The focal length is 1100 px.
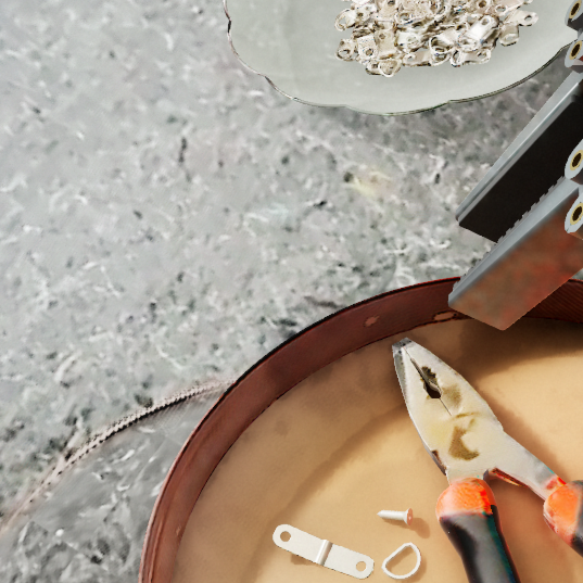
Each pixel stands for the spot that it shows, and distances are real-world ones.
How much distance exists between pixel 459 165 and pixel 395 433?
0.422ft

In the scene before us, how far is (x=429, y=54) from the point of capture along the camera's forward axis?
0.49 meters

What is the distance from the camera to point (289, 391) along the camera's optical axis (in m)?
0.41

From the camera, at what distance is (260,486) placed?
395mm

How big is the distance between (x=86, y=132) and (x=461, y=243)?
0.657 feet

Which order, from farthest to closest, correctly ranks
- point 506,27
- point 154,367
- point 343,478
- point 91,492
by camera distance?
point 506,27 → point 154,367 → point 91,492 → point 343,478

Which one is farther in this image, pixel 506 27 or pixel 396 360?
pixel 506 27

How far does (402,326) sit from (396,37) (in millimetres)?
158

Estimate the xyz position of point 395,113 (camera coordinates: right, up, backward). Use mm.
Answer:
(42, 72, -447)

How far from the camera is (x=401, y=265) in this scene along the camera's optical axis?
43.9cm

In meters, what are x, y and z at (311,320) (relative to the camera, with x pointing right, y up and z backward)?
(0.008, -0.012, -0.434)

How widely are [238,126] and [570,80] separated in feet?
0.71

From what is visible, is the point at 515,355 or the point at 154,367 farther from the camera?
the point at 154,367

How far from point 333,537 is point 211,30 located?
0.28 m

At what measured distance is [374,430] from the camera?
39.6cm

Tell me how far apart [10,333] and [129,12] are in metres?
0.20

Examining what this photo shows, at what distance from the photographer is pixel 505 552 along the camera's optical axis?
34.2 centimetres

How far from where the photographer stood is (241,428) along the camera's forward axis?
407mm

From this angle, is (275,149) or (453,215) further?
(275,149)

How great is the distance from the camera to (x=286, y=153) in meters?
0.49

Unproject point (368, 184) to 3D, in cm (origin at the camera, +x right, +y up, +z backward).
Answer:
(3.3, 4.6, -46.8)

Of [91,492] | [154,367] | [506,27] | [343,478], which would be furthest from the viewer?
[506,27]

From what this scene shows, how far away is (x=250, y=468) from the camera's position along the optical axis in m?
0.40
